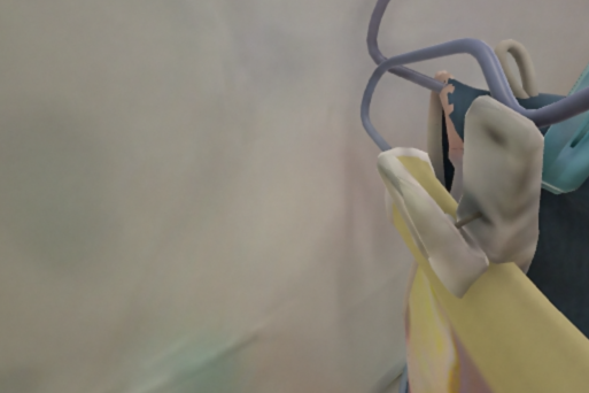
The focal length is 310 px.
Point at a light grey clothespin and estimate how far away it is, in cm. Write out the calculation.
Location: (482, 223)
Opposite edges: (412, 238), (542, 160)
Size in pixels = sqrt((542 - 412)^2 + (238 - 160)^2) = 152 px
Real size ≈ 3.1 cm
Distance = focal length * real size / size in pixels = 310 * 3.1 / 152 = 6.3 cm
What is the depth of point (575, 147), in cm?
8.6
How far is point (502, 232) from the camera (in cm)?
6.4
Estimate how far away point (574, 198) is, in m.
0.09
